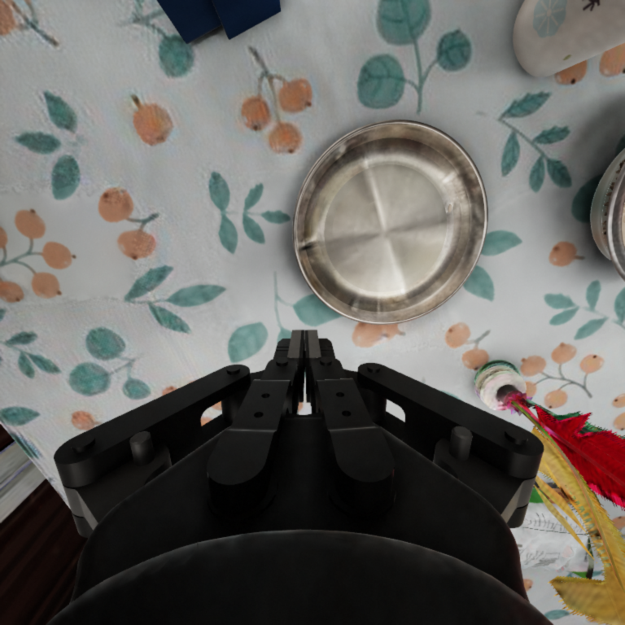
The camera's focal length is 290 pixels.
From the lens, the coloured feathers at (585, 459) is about 7 inches away.
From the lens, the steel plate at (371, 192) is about 8 inches away.
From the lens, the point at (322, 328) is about 10 inches away.
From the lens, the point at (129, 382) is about 10 inches away.
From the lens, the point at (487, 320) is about 10 inches away.
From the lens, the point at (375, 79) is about 8 inches away.
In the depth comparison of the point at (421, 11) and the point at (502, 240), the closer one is the point at (421, 11).
